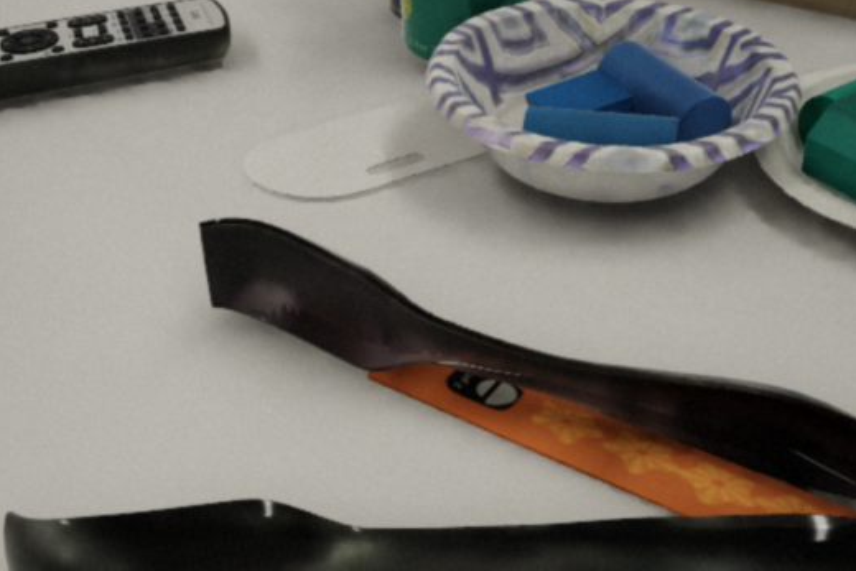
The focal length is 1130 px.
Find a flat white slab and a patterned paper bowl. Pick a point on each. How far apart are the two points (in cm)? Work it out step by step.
Flat white slab: pixel (346, 143), depth ≈ 50.4 cm
Patterned paper bowl: pixel (553, 41), depth ≈ 51.9 cm
Difference across the image ≈ 10.7 cm
Depth difference = 51.9 - 50.4 = 1.5 cm
Straight-line distance = √(difference across the image² + depth difference²) = √(10.7² + 1.5²) = 10.8 cm
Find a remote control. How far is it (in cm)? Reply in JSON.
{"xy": [120, 38], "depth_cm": 56.4}
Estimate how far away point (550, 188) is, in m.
0.45
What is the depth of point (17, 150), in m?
0.52
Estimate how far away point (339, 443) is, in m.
0.35
